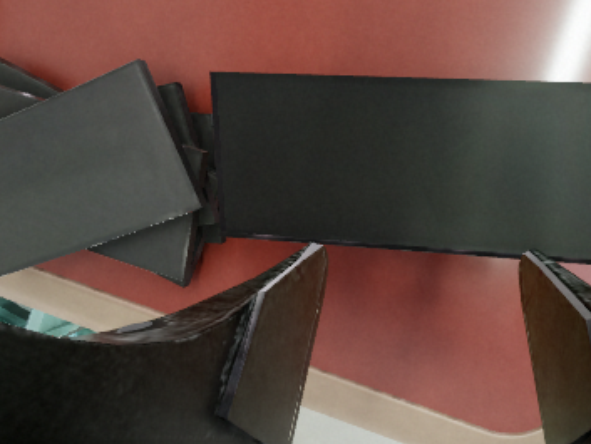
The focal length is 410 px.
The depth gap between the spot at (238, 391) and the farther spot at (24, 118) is 0.212 m.
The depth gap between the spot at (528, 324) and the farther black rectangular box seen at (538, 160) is 0.033 m.
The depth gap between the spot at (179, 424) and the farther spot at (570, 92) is 0.066 m.
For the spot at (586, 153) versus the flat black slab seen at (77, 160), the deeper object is the flat black slab seen at (77, 160).
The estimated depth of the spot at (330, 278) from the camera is 0.294 m.
